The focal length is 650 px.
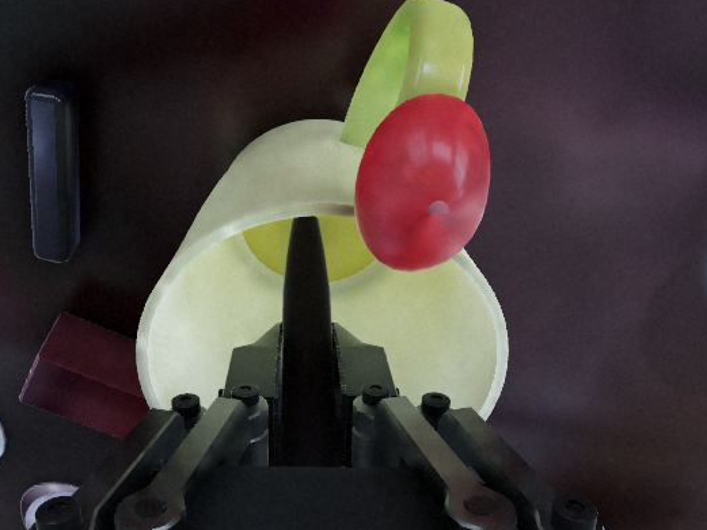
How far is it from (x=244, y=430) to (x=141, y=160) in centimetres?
13.3

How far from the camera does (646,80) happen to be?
0.759 feet

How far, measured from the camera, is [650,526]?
0.356m

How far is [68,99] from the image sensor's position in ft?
0.675

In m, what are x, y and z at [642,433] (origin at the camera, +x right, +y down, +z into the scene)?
(0.135, 0.079, 0.320)

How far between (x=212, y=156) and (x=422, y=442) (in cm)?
14.8

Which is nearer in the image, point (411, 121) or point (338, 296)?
point (411, 121)

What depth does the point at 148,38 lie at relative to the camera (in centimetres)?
21.1

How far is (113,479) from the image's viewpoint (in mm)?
107

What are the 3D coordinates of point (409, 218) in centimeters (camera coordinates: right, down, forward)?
(1.0, -0.9, 12.6)

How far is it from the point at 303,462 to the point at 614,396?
196mm

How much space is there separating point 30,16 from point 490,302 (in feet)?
0.561

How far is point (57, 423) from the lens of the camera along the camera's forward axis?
0.296m

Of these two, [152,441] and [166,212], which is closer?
[152,441]

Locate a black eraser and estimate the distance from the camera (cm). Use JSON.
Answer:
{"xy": [59, 218], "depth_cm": 22.2}

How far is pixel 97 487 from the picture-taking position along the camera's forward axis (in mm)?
105

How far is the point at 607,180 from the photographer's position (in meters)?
0.250

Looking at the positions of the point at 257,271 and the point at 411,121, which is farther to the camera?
the point at 257,271
